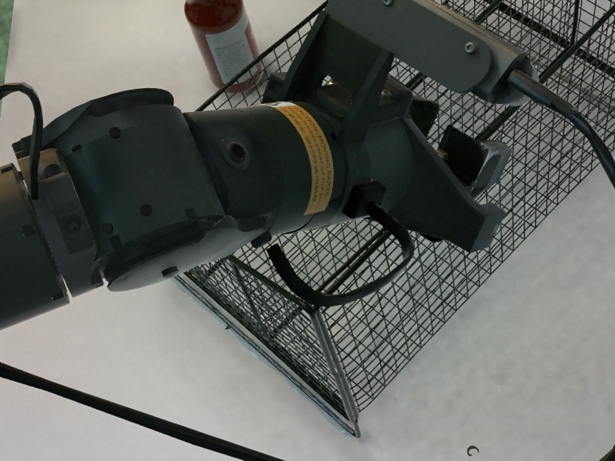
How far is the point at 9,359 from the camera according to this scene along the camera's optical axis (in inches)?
32.59

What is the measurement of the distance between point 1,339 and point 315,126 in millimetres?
495

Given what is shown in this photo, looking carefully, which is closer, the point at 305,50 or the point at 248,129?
the point at 248,129

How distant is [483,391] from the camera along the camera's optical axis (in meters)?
0.753

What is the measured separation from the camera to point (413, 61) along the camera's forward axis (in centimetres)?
42.4

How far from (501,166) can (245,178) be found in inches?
7.74

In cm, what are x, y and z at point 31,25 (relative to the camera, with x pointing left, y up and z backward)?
(27.0, 20.1, -100.5)

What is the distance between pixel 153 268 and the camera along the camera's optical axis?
0.373m

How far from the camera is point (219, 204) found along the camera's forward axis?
15.12 inches

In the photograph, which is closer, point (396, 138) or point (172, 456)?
point (396, 138)

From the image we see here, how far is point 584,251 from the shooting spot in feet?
2.606

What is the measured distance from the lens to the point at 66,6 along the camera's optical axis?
101.0 cm

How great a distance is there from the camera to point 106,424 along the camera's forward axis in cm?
78.7

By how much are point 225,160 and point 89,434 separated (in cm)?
45.3

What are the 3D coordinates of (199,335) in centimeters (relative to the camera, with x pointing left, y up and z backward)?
(8.5, -8.3, -81.1)

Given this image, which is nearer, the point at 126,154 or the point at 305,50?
the point at 126,154

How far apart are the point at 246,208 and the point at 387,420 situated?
0.394m

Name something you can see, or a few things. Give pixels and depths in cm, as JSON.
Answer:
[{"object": "black wire rack", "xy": [307, 382], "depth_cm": 73.1}]
